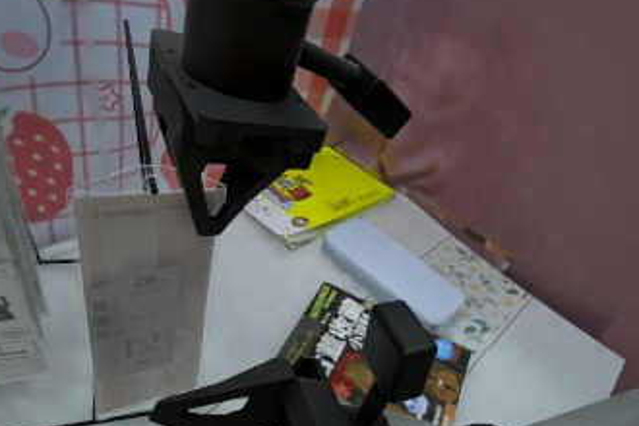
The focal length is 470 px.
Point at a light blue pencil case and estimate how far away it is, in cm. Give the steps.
Location: (368, 243)
Edge pixels: (330, 228), (451, 317)
Apparent size = sqrt((451 - 330)^2 + (317 - 228)^2) = 150 px
Physical size ≈ 20.4 cm
Distance from the camera = focal length * physical size / apparent size = 470 * 20.4 / 150 = 63.9 cm
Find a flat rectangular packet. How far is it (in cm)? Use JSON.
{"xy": [128, 297], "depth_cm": 30.5}
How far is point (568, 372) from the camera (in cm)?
61.2
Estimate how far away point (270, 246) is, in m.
0.648
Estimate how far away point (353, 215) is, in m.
0.738
